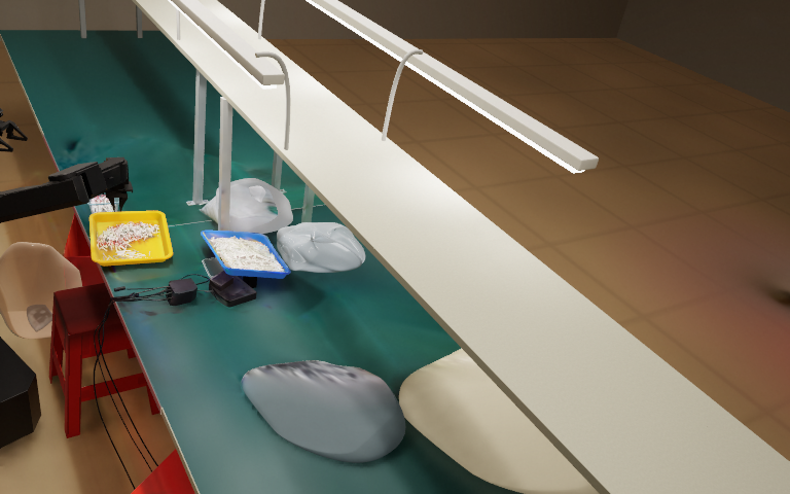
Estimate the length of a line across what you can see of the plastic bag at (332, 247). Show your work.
True size ≈ 32.2 cm
Opposite edges: (276, 247), (363, 247)
Size in the image = 363 - 276 = 87 px
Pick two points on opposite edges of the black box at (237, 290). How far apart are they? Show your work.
True size ≈ 16.0 cm
Opposite edges: (208, 285), (256, 294)
Size in the image = √((256 - 208)² + (294 - 285)²) = 49 px
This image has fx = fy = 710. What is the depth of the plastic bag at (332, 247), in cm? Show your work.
Distance = focal length × true size / size in the image = 710 × 32.2 / 87 = 262.8 cm
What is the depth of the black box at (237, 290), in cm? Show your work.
Distance = focal length × true size / size in the image = 710 × 16.0 / 49 = 231.8 cm
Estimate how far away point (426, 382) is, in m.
2.044
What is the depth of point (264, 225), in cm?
266.3
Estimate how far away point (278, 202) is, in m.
2.709
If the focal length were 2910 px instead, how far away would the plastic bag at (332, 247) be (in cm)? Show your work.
Distance = focal length × true size / size in the image = 2910 × 32.2 / 87 = 1077.0 cm
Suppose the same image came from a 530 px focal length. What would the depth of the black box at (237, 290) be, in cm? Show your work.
Distance = focal length × true size / size in the image = 530 × 16.0 / 49 = 173.1 cm
